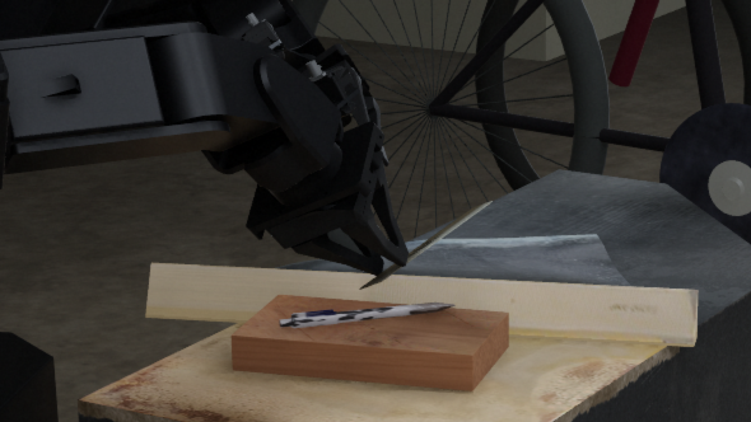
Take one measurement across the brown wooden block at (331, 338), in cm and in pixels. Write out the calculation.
Actual span: about 20.8 cm
Edges: (235, 331), (503, 352)
Apparent span = sqrt((503 - 235)^2 + (352 - 331)^2) = 269 px
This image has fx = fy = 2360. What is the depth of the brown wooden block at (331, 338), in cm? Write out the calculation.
Depth = focal length * actual span / apparent span = 2360 * 20.8 / 269 = 182.5 cm
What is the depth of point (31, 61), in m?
1.49
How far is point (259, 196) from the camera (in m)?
1.68
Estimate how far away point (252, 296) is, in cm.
194.2
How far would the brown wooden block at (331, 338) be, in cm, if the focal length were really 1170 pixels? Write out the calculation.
Depth = focal length * actual span / apparent span = 1170 * 20.8 / 269 = 90.5 cm
